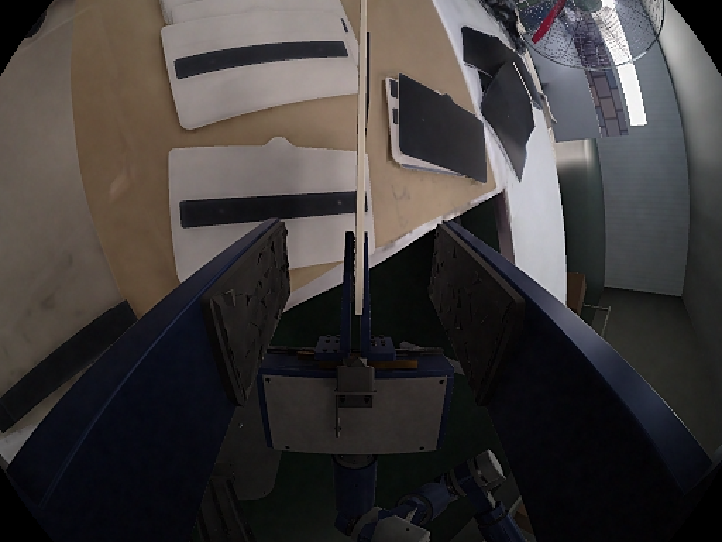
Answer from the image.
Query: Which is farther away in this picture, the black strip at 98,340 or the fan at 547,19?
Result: fan
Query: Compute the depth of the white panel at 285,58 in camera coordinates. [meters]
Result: 0.302
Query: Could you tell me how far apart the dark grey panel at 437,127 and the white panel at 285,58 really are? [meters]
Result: 0.304
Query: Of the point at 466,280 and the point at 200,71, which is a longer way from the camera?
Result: point at 200,71
